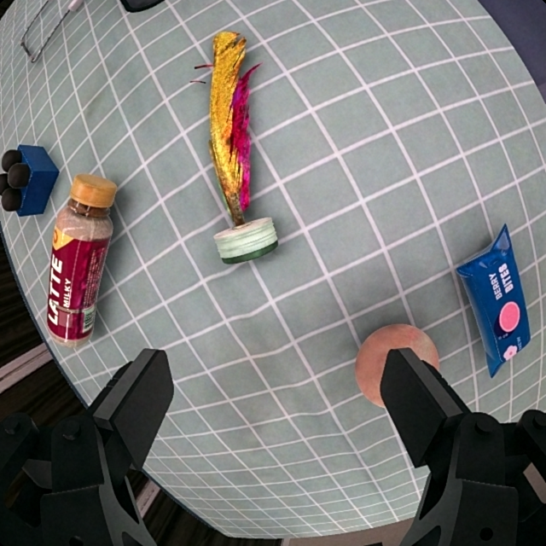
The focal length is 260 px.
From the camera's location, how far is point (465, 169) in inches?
6.06

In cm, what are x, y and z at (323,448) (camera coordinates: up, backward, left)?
(-18.7, -23.6, -5.4)

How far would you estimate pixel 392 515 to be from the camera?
26.1cm

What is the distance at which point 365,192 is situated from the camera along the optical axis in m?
0.173

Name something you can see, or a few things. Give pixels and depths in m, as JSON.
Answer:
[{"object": "red coffee bottle", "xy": [77, 243], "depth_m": 0.170}, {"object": "blue snack packet", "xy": [498, 265], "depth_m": 0.138}, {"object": "toy block", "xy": [32, 161], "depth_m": 0.182}]

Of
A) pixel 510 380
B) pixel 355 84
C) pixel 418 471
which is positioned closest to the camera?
pixel 355 84

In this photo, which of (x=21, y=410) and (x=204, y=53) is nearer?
(x=204, y=53)

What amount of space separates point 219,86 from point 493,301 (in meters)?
0.256

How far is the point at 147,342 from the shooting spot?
0.240 meters

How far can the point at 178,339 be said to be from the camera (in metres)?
0.231

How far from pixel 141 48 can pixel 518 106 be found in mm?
349

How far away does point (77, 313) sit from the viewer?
7.81 inches

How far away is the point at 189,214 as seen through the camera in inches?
7.79

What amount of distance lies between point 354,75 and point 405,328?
0.187 meters

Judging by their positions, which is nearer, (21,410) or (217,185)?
(217,185)

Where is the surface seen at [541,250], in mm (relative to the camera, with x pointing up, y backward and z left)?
(21, -151, -245)

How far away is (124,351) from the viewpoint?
0.249 metres

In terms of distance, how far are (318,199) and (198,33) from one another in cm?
18.8
